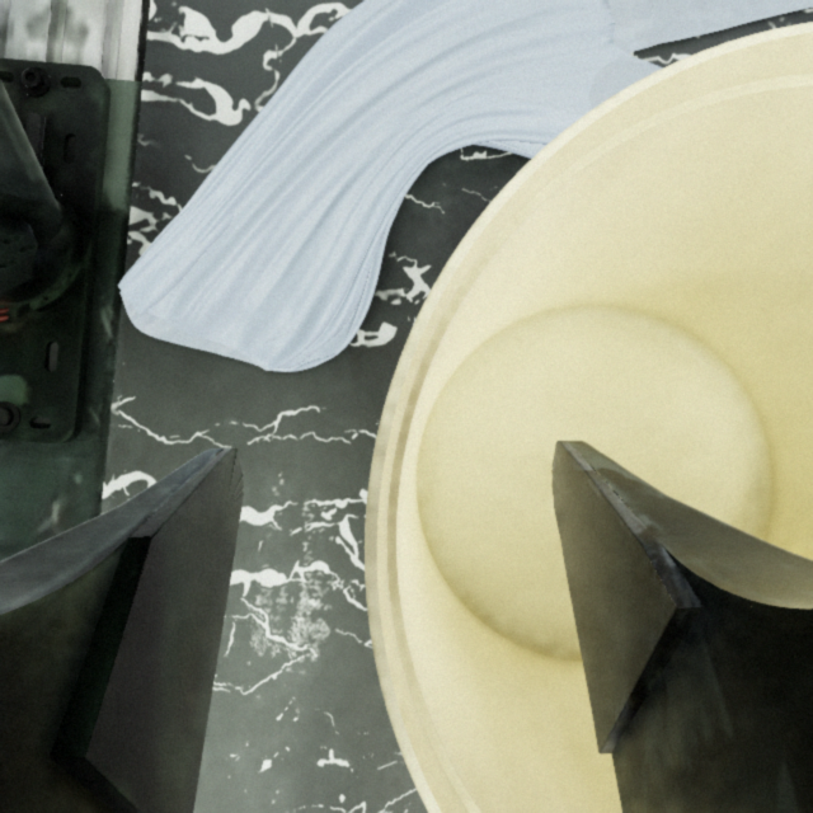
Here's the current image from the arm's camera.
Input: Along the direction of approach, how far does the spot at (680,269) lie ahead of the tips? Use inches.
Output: Approx. 6.7 inches
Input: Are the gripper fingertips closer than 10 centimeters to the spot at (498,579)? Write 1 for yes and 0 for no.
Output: 0
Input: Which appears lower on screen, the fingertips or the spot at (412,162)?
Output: The fingertips
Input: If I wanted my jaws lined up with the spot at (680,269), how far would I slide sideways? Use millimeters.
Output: Right: 124 millimeters
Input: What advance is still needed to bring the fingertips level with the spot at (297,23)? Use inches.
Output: Approx. 13.3 inches
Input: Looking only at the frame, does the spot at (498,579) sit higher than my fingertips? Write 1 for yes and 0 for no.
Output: 0
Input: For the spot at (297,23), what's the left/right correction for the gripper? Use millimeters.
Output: Left: 54 millimeters
